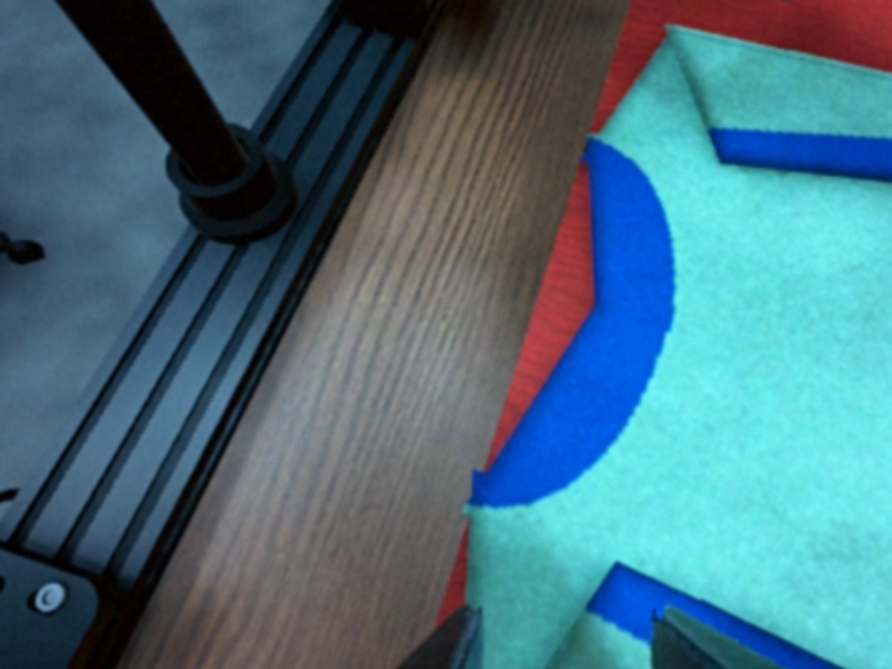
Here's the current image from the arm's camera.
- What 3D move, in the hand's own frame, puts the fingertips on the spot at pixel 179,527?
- Left by 0.150m / down by 0.038m / forward by 0.116m.
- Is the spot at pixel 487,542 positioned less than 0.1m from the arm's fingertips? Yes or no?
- Yes.
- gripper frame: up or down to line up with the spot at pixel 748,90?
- Up.
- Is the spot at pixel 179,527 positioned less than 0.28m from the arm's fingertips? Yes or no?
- Yes.
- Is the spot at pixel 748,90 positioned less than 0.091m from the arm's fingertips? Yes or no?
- No.
